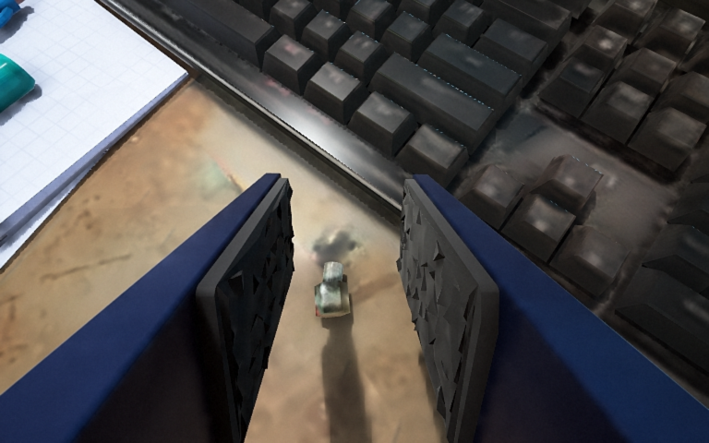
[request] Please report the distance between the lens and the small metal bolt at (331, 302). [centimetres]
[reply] 11.9 cm
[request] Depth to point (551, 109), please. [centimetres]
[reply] 14.5 cm
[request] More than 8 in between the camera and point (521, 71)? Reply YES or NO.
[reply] NO
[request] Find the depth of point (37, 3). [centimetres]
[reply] 18.2 cm
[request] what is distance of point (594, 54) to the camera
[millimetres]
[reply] 138 mm
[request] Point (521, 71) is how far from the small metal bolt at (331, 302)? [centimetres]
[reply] 11.9 cm
